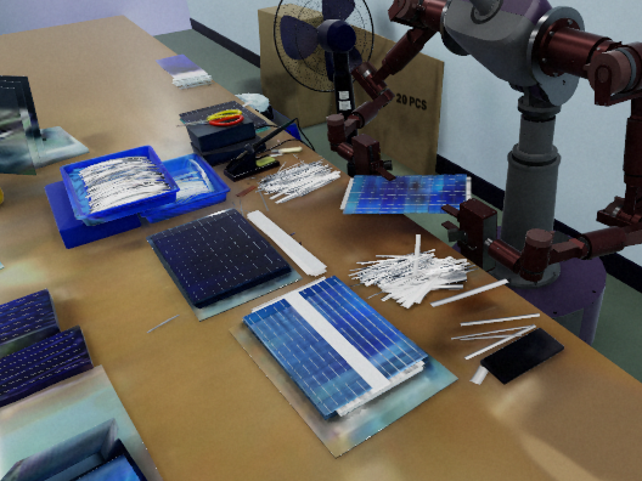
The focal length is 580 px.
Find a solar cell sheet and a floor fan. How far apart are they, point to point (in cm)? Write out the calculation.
Solar cell sheet: pixel (451, 188), depth ~ 154.9 cm
Floor fan: pixel (293, 39), depth ~ 210.8 cm
Gap in the image plane ~ 83.5 cm
Depth gap = 210.8 - 154.9 = 55.9 cm
Straight-line distance = sqrt(gap in the image plane**2 + depth gap**2) = sqrt(83.5**2 + 55.9**2) = 100.5 cm
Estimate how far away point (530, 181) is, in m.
1.727
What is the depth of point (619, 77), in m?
1.153
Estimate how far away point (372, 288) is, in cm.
122.7
